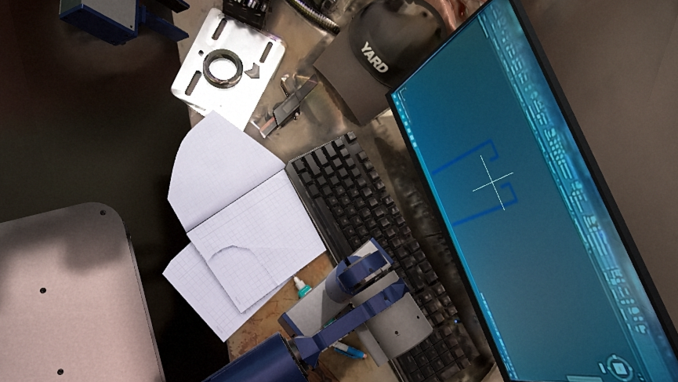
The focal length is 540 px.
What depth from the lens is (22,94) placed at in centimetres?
157.2

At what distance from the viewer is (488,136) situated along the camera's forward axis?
0.714 m

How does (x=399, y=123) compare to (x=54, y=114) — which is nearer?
(x=399, y=123)

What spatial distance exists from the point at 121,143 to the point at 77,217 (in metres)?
0.462

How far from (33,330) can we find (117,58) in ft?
2.936

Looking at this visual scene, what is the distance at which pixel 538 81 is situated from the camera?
2.069 feet

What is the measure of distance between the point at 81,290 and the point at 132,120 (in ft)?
2.103

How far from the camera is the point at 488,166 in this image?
0.727 metres

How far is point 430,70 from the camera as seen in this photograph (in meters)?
0.774

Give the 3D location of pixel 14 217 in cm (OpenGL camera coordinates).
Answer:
(-91.6, -7.5, -149.0)

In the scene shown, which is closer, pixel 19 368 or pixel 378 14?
pixel 378 14

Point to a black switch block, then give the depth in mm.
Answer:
[248, 0], 924 mm

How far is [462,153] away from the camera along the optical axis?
761 mm

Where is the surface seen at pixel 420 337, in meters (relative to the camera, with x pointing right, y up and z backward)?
(0.077, -0.138, -0.507)

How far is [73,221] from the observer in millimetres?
1196

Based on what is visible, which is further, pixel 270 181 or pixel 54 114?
pixel 54 114

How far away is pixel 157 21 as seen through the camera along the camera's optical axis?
2.450 ft

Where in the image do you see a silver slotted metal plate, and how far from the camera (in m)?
(251, 46), 0.952 m

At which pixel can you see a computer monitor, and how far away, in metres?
(525, 187), 0.684 metres

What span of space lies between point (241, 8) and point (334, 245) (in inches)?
17.45
